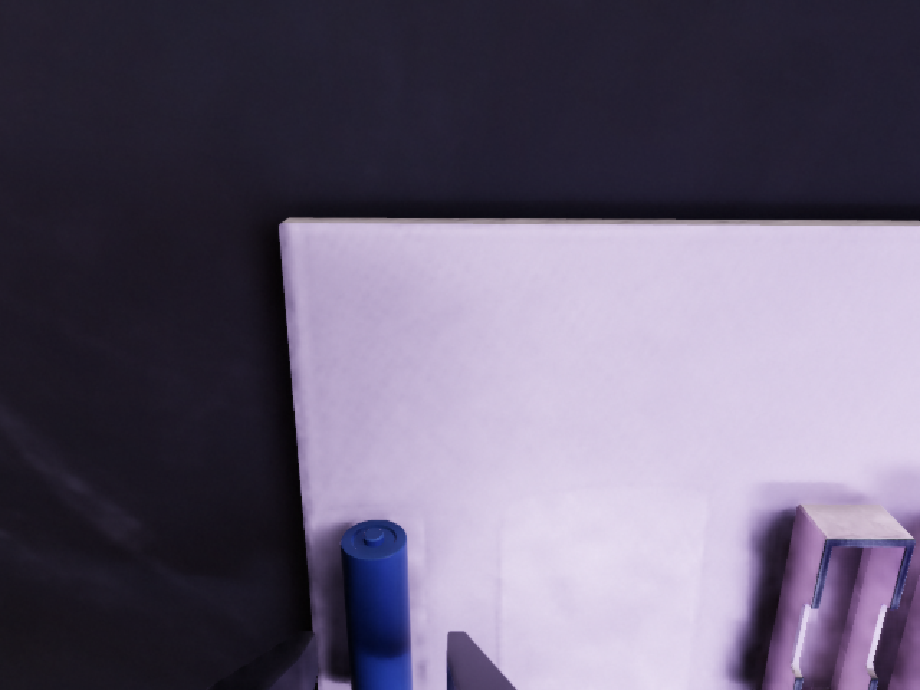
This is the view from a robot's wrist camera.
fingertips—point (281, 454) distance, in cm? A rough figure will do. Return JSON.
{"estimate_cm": 5}

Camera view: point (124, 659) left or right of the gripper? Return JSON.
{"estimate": "left"}

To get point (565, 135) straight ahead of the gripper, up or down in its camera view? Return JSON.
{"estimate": "up"}

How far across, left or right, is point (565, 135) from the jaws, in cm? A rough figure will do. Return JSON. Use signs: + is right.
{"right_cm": 4}

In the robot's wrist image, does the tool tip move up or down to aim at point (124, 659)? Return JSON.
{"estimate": "down"}

